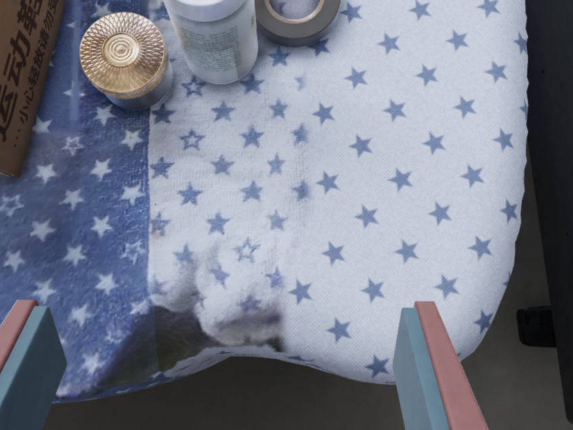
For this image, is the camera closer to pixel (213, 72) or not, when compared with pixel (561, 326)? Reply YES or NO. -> YES
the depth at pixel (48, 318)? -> 12.4 centimeters
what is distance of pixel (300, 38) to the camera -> 37.2 centimeters
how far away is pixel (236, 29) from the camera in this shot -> 31.4 centimeters
